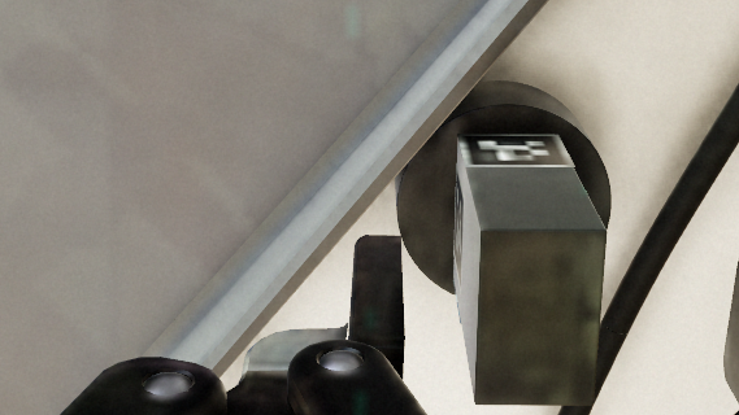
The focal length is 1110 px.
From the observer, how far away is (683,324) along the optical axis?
9.69 inches

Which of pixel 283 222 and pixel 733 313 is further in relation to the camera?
pixel 283 222

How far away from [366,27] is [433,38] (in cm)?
1.3

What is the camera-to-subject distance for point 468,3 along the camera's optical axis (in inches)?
8.56

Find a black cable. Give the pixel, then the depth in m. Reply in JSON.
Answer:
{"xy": [733, 121], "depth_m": 0.216}

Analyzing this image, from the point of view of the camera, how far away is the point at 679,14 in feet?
0.727

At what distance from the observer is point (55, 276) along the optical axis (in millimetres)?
239

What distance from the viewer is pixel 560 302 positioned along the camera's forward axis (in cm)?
17.0

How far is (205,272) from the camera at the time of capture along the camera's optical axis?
23.8 centimetres

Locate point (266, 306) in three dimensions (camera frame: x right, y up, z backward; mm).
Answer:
(-20, -19, -216)

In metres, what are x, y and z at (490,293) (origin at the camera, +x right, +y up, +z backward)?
(0.018, -0.013, -0.170)

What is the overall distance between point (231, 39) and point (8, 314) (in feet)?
0.260

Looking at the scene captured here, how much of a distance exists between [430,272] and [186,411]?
114 millimetres

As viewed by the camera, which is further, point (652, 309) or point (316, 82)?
point (652, 309)

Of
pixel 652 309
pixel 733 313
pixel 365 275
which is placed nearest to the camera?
pixel 365 275

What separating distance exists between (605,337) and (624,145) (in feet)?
0.134

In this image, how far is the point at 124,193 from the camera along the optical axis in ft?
0.761

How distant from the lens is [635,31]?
8.77 inches

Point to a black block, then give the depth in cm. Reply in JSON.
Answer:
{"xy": [513, 149], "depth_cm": 20.2}
